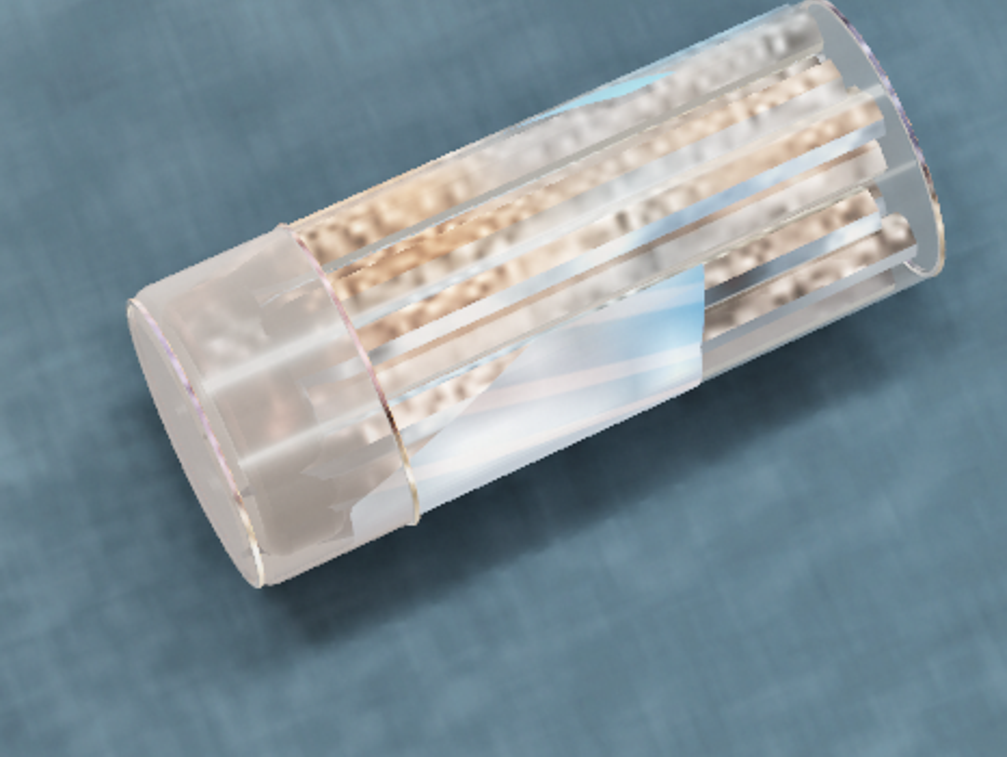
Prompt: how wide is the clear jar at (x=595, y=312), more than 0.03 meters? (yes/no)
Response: Yes

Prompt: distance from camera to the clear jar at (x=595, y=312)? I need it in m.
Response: Approx. 0.782 meters

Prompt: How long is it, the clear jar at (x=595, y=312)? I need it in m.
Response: Approx. 0.090 meters

